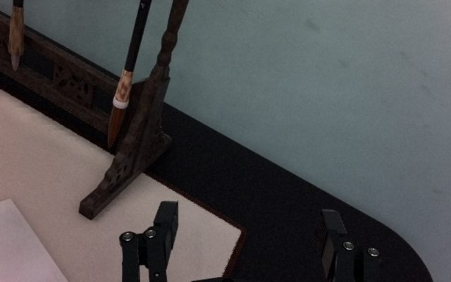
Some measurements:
Which one is the hand closer to, the black hanging brush at (15,44) or the dark brown wooden brush rack at (146,107)?
dark brown wooden brush rack

Are the gripper fingertips closer than 5 in to point (258,235)? Reply YES or NO.
NO

Is point (284,17) less than 7 in away from the gripper tips or not? Reply YES or NO.
NO

Sideways, where's point (222,185) compared to the fingertips in inches? Positive means right.
-1.0

